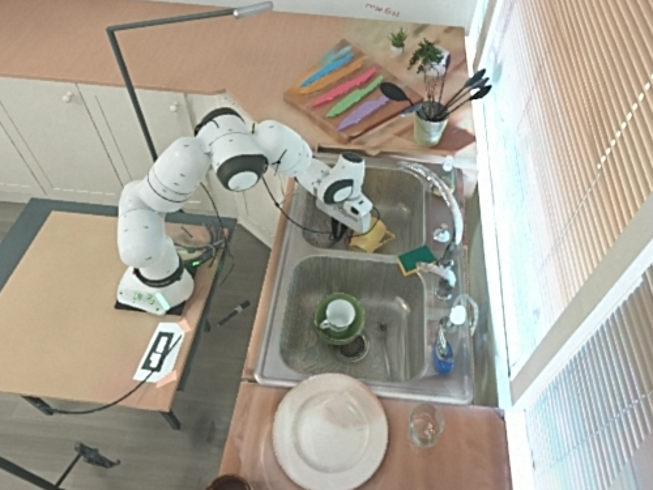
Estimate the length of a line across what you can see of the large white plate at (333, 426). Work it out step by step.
Real size ≈ 26.6 cm
Opposite edges: (272, 433), (387, 433)
Size in pixels = 387 - 272 = 115 px
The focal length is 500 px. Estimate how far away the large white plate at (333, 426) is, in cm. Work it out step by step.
Distance from the camera = focal length · real size / size in pixels = 500 · 26.6 / 115 = 115.7 cm
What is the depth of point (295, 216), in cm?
159.4
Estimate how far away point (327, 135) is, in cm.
184.6
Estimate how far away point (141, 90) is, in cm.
203.8
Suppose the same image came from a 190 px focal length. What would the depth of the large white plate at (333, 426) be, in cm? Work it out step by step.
Distance from the camera = focal length · real size / size in pixels = 190 · 26.6 / 115 = 43.9 cm
